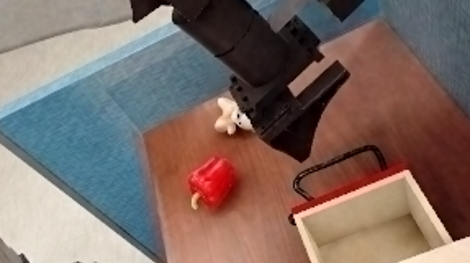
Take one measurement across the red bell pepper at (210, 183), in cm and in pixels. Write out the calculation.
Physical size ≈ 6.9 cm
Edges: (191, 199), (233, 166)
Size in pixels = sqrt((233 - 191)^2 + (199 - 166)^2) = 53 px
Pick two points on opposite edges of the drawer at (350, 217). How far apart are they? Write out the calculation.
Physical size ≈ 11.5 cm
Edges: (301, 238), (418, 189)
Size in pixels = sqrt((418 - 301)^2 + (238 - 189)^2) = 127 px
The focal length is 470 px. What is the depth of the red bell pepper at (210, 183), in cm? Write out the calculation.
Distance from the camera = focal length * physical size / size in pixels = 470 * 6.9 / 53 = 61.2 cm
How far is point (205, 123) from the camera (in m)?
0.707
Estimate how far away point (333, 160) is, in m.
0.531
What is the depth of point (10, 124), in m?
0.760
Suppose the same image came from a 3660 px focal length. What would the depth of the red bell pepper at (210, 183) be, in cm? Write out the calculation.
Distance from the camera = focal length * physical size / size in pixels = 3660 * 6.9 / 53 = 476.5 cm
